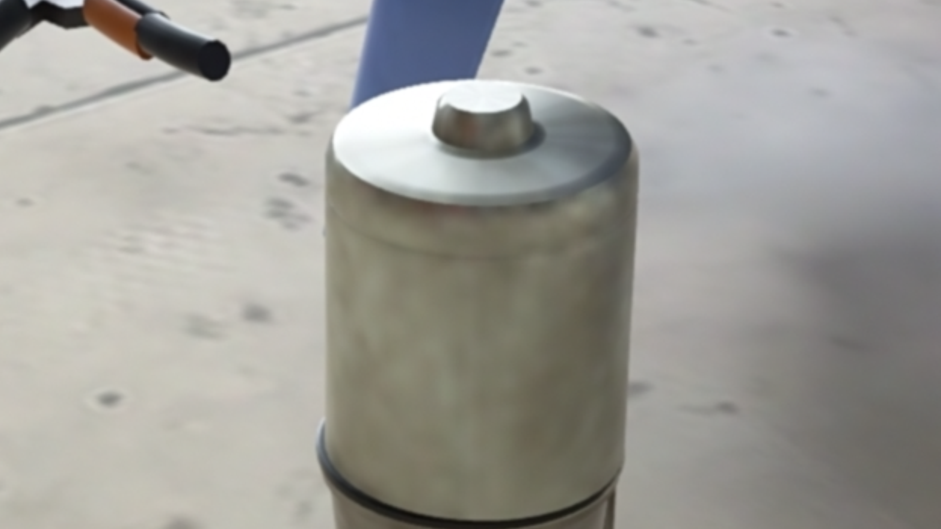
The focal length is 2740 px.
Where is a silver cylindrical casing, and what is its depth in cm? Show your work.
Position in the image: (494, 275)
Endpoints: (464, 519), (486, 81)
Apparent size = sqrt((486 - 464)**2 + (519 - 81)**2) = 439 px
Actual size ~ 8.2 cm
Distance from the camera = focal length * actual size / apparent size = 2740 * 8.2 / 439 = 51.2 cm
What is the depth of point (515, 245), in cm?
48.7
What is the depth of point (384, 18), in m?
0.677
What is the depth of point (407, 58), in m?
0.674
